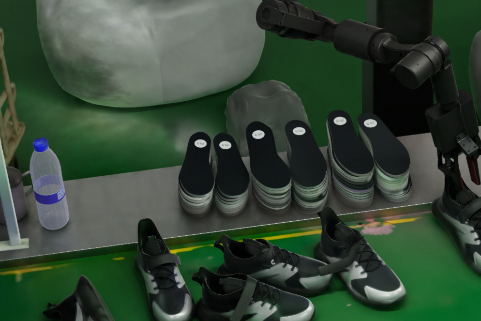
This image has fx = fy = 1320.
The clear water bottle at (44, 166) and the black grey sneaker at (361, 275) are 0.70 m apart.
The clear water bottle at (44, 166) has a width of 0.07 m.
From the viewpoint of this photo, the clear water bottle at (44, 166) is 2.81 m away.
